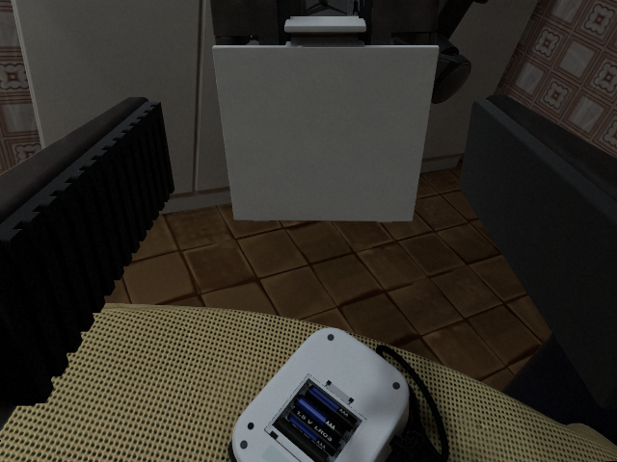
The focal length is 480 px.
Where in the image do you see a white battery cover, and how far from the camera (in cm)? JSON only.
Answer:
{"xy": [301, 116], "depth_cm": 12.5}

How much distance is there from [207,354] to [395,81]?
1.184 ft

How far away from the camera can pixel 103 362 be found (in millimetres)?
403

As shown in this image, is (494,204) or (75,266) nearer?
(75,266)

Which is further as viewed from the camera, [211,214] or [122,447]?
[211,214]

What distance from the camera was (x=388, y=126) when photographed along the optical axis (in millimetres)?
126

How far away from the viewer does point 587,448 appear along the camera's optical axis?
43.1cm

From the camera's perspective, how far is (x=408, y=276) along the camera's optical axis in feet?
5.733

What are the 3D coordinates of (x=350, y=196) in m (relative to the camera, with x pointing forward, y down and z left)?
(0.139, -0.010, -0.012)

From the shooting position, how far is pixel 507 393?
696 mm

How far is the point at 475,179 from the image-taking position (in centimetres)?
9.8

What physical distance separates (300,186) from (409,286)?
162.9 cm

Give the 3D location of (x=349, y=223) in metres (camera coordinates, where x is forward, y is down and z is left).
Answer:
(1.909, -0.029, -0.164)

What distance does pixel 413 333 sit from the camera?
1.554 metres

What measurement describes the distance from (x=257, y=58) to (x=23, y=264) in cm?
8.0

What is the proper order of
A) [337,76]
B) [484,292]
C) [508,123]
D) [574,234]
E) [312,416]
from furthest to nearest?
[484,292]
[312,416]
[337,76]
[508,123]
[574,234]

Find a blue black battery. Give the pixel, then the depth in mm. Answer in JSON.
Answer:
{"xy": [313, 415], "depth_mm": 354}

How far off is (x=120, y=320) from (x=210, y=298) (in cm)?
108.1

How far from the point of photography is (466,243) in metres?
1.956
